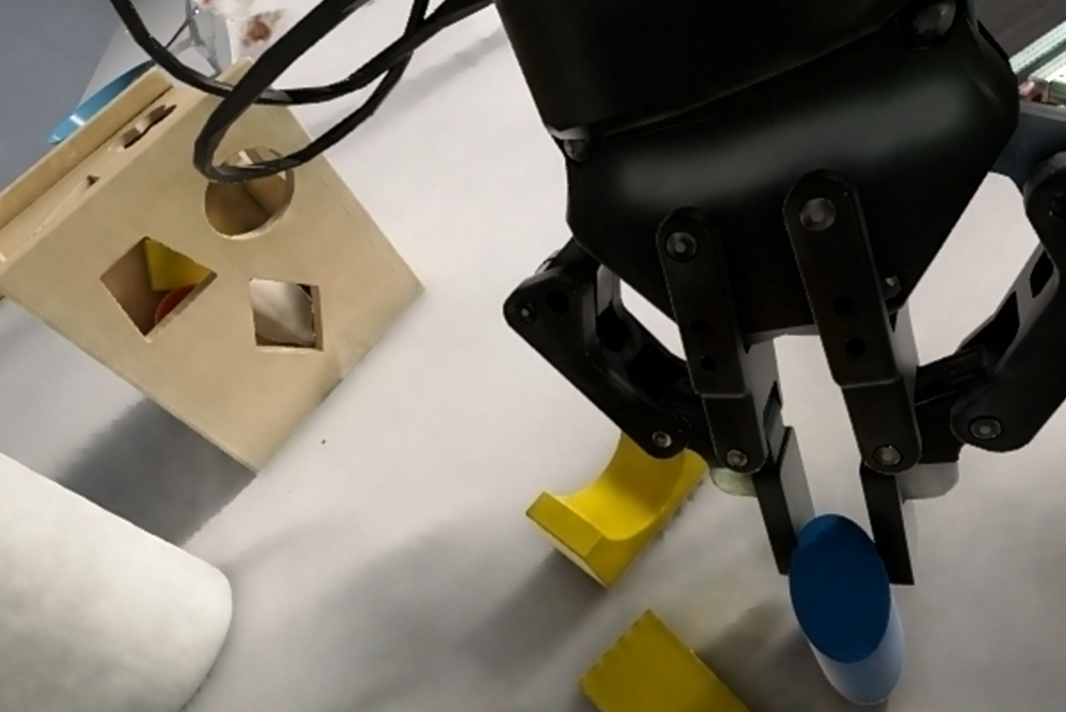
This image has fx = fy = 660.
How far away from the viewer does the yellow wedge sit? Use cm. Reply in plain English.
The camera sees the yellow wedge at a depth of 18.1 cm.

For this image, determine the depth of the shape sorter box seen at <47, 256>. Use cm. Reply in plain English.
Relative to the camera, the shape sorter box seen at <47, 256> sits at a depth of 25.8 cm.

Which has the larger depth value, the yellow arch block seen at <624, 495> or the blue cylindrical block seen at <852, 609>? Reply in plain English.
Of the yellow arch block seen at <624, 495> and the blue cylindrical block seen at <852, 609>, the one with the larger depth is the yellow arch block.

Exceeds 1 cm in width: the blue cylindrical block seen at <852, 609>?
Yes

